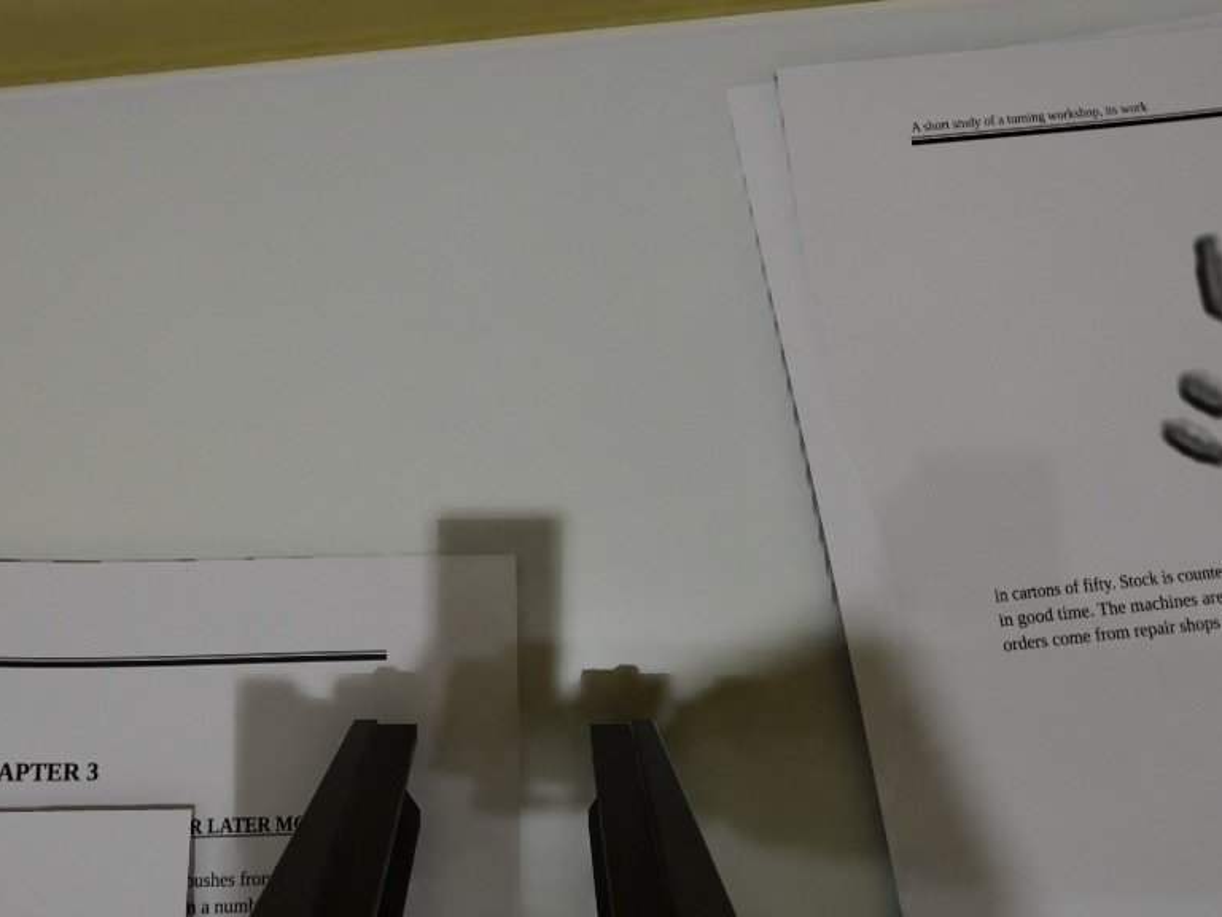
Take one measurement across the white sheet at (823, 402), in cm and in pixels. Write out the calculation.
True size ≈ 16.0 cm
Edge pixels: (755, 84), (900, 761)
Apparent size = √((900 - 755)² + (761 - 84)²) = 692 px
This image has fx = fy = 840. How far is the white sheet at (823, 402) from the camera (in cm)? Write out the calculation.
Distance from the camera = focal length × true size / apparent size = 840 × 16.0 / 692 = 19.4 cm
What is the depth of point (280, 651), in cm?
18.6
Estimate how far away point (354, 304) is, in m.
0.199
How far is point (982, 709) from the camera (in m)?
0.182
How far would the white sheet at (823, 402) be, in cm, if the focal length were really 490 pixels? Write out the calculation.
Distance from the camera = focal length × true size / apparent size = 490 × 16.0 / 692 = 11.3 cm
